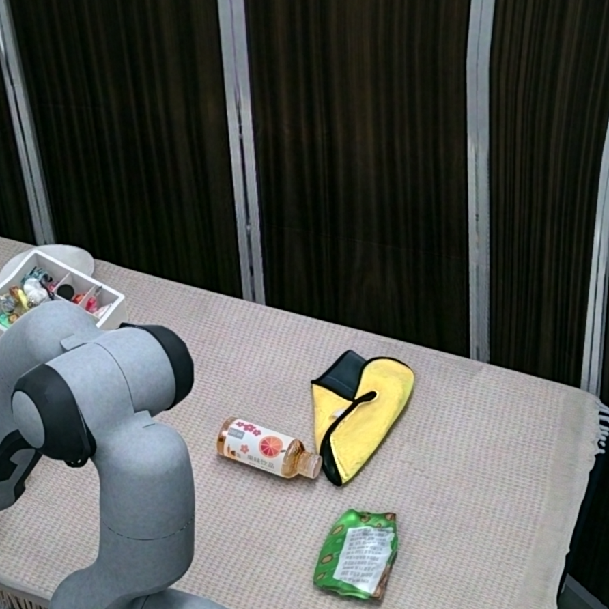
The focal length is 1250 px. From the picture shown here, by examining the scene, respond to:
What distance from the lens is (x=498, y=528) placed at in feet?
6.71

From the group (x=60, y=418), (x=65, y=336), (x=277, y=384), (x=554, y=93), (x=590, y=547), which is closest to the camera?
(x=60, y=418)

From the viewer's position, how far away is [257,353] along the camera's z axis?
232.4 centimetres

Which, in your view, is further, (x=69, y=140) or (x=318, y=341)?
(x=69, y=140)

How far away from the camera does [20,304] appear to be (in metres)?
2.14

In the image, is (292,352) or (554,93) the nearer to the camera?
(554,93)

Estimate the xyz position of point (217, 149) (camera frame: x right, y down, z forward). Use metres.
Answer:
(-0.187, -0.334, 2.687)

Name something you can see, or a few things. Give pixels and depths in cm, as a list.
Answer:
- green snack packet (371, 555): 197.5 cm

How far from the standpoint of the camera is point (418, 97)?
243.7cm

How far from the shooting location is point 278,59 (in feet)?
8.07

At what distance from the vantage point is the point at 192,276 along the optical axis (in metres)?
3.01

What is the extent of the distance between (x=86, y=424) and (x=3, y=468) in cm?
30.5

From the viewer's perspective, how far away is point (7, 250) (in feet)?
8.36

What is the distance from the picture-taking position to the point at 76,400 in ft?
4.46

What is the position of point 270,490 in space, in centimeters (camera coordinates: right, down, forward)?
(-5.8, 31.2, 210.6)

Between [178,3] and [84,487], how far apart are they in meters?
0.95

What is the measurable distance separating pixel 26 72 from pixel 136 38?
0.28 metres

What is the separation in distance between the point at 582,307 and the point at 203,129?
35.89 inches
